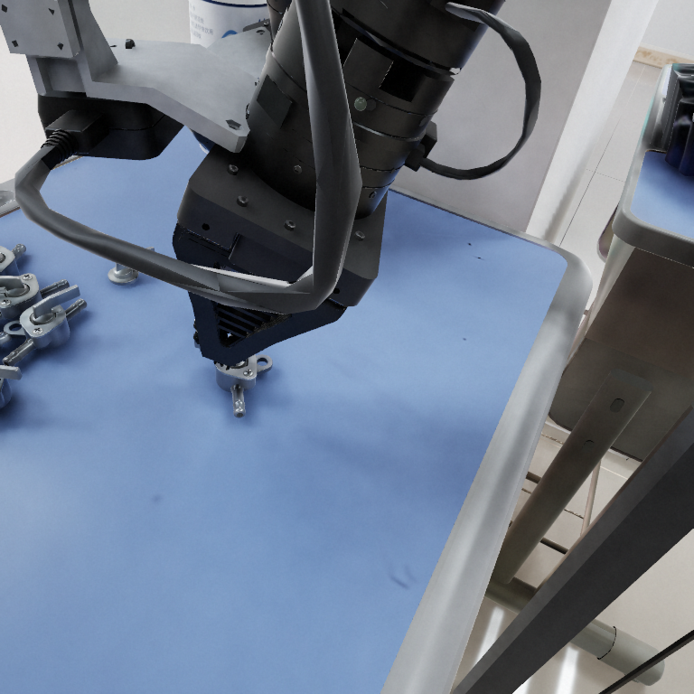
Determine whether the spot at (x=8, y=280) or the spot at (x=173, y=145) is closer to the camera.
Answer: The spot at (x=8, y=280).
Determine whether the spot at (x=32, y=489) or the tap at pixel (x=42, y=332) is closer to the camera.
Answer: The spot at (x=32, y=489).
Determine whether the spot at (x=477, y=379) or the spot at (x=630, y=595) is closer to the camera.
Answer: The spot at (x=477, y=379).
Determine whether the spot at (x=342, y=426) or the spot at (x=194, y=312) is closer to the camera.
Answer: The spot at (x=194, y=312).
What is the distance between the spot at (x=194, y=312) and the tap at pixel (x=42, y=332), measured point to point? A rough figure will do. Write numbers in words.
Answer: Eleven centimetres.
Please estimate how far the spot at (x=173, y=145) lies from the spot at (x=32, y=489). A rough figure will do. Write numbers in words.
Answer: Thirty-four centimetres.
